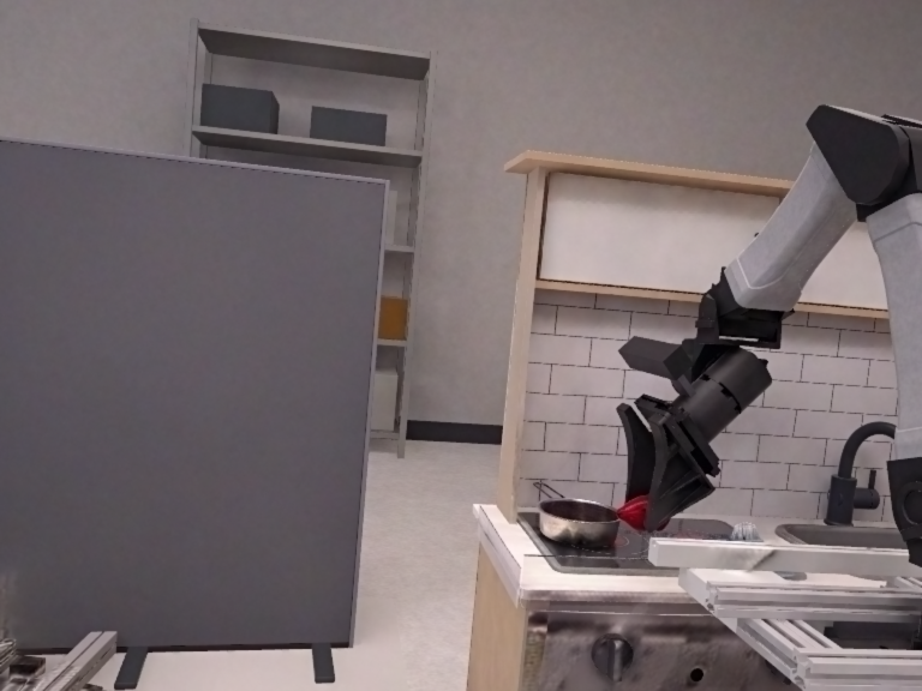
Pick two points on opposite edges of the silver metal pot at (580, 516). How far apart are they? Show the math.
Real span: about 9.2 cm
Edge pixels: (537, 507), (616, 534)
Span in the image = sqrt((616 - 537)^2 + (534 - 507)^2) = 83 px
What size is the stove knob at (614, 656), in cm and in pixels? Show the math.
Real span: about 4.1 cm
Edge pixels: (595, 641), (628, 667)
Span in the image = sqrt((628 - 595)^2 + (667 - 641)^2) = 42 px
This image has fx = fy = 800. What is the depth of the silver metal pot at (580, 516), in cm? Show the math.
Distance = focal length * real span / span in the image = 800 * 9.2 / 83 = 88.7 cm
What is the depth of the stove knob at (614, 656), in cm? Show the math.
Distance = focal length * real span / span in the image = 800 * 4.1 / 42 = 78.1 cm
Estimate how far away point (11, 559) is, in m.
1.559
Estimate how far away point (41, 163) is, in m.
1.503
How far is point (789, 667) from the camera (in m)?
0.526
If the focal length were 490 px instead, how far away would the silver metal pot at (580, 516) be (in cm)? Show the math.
Distance = focal length * real span / span in the image = 490 * 9.2 / 83 = 54.3 cm
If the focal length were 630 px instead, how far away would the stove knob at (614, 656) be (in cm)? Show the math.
Distance = focal length * real span / span in the image = 630 * 4.1 / 42 = 61.5 cm
